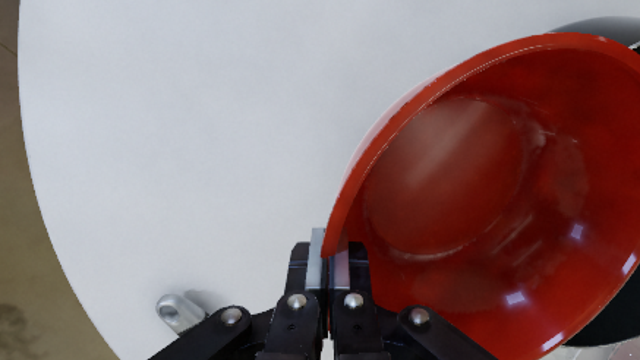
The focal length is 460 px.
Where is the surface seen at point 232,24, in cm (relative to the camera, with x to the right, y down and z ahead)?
(-5.9, -10.6, 30.9)

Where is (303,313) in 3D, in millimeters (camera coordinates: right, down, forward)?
(-4, 37, 132)

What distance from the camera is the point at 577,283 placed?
0.741 feet

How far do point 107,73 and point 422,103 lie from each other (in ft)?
0.816

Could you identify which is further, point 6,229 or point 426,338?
point 6,229

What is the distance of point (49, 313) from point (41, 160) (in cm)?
109.1

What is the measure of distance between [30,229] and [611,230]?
4.025 feet

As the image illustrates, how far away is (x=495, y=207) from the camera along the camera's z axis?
0.241 m

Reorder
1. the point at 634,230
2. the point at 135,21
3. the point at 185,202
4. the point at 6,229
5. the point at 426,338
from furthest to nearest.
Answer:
the point at 6,229 > the point at 185,202 > the point at 135,21 > the point at 634,230 > the point at 426,338

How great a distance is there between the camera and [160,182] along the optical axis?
1.150 ft

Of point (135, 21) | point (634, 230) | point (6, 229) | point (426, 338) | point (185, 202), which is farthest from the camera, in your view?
point (6, 229)

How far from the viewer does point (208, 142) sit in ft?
1.125

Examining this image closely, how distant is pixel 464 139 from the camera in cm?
21.4

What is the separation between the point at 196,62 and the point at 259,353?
0.810 feet

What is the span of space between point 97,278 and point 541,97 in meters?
0.347

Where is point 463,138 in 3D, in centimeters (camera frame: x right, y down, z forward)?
(6.8, -2.0, 21.3)

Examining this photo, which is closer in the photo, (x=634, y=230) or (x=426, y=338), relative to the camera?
(x=426, y=338)

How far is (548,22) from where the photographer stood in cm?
34.3

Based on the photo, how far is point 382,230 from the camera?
22.6 centimetres

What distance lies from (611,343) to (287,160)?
0.291 metres

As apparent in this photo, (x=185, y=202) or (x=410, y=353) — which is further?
(x=185, y=202)

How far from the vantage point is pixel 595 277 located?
221 mm

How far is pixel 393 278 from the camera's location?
0.233 meters
